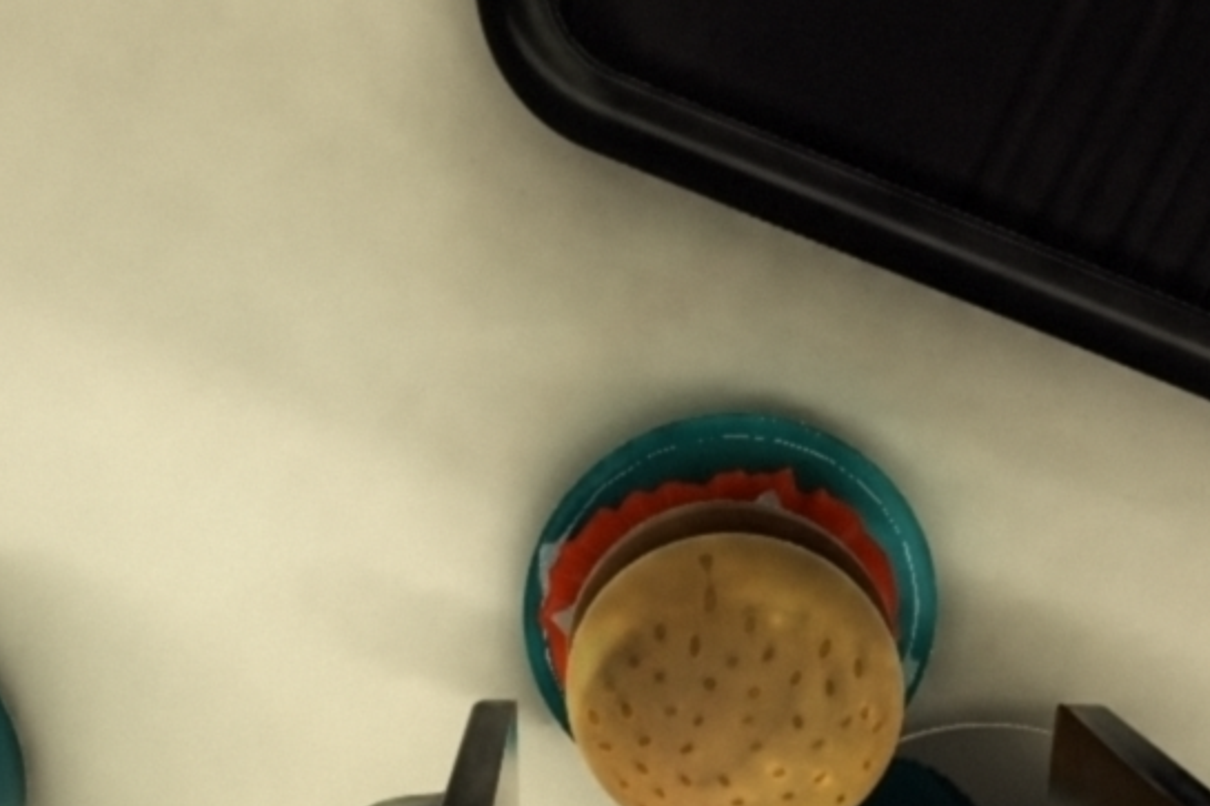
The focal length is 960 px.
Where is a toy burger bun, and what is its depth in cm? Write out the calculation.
Location: (742, 656)
Edges: (566, 692), (903, 692)
Span in pixels = 903 - 566 = 337 px
True span ~ 6.3 cm
Distance from the camera = focal length * true span / span in pixels = 960 * 6.3 / 337 = 17.9 cm
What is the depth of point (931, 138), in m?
0.213
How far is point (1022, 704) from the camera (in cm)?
24.7
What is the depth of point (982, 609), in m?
0.241
